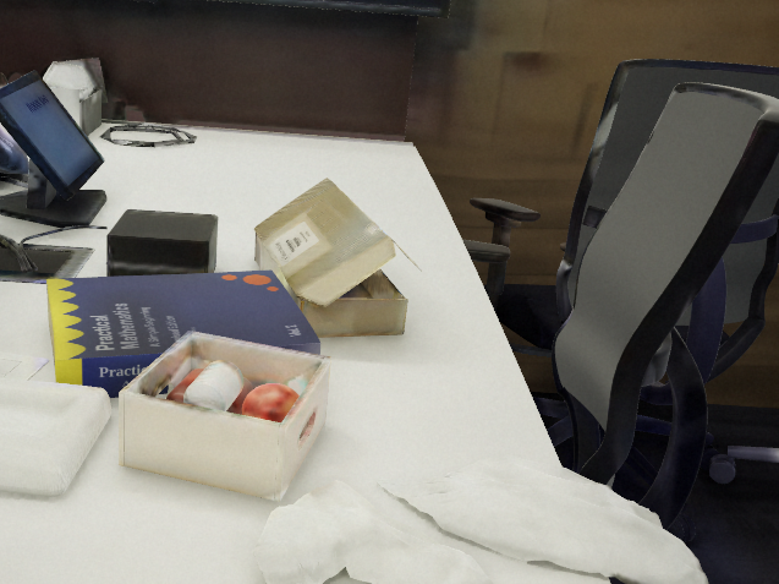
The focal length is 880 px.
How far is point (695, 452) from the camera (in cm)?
123.7
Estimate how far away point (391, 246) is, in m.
0.90
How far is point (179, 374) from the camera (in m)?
0.75
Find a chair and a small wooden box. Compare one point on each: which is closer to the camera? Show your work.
Chair: pixel (669, 185), depth ≈ 128.5 cm
Small wooden box: pixel (168, 425), depth ≈ 65.0 cm
Comparison: 65.0 < 128.5
Closer: small wooden box
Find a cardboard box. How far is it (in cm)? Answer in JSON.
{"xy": [345, 260], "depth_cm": 92.5}
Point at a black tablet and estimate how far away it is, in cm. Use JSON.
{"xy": [62, 167], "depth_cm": 120.9}
